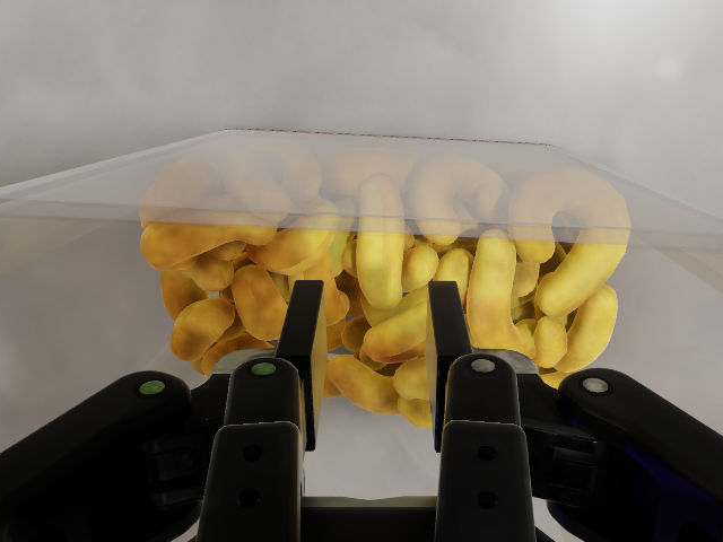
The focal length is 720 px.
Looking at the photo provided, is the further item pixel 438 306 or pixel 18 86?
pixel 18 86

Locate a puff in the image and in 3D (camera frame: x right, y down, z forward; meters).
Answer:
(388,288), at (0.008, 0.005, 0.221)

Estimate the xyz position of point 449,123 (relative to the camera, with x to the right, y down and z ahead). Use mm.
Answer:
(30, -50, 246)

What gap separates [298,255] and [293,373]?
0.301 feet

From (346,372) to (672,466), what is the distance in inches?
5.49

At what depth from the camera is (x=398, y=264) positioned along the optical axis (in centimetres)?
21.9

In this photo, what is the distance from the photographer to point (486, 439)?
10.0 centimetres

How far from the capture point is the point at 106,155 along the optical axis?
0.838ft

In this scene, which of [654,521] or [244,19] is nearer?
[654,521]

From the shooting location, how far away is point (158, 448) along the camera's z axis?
12.0cm

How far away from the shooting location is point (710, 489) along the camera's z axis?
0.318 ft

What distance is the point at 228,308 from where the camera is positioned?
23.1cm

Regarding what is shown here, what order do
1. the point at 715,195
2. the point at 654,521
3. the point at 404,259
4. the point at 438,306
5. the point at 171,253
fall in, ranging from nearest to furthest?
the point at 654,521
the point at 438,306
the point at 171,253
the point at 404,259
the point at 715,195

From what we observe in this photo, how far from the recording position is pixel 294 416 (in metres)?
0.114

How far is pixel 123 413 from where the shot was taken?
0.380 feet

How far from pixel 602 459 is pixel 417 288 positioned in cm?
11.6

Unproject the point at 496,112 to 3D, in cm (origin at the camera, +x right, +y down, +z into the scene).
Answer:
(4.6, -5.4, 24.4)
